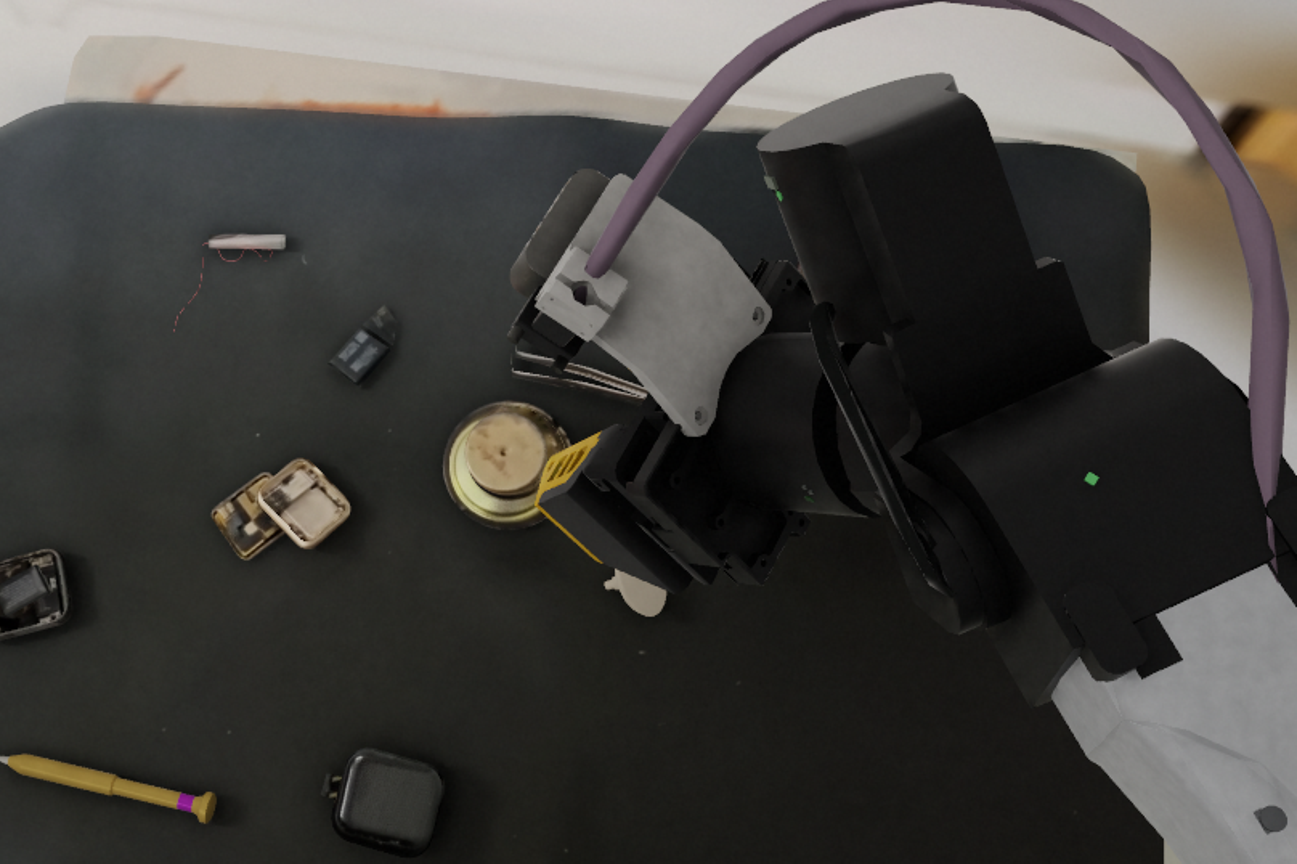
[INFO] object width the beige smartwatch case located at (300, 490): 41 mm
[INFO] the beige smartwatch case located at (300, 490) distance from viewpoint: 860 mm
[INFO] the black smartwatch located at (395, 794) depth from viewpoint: 793 mm
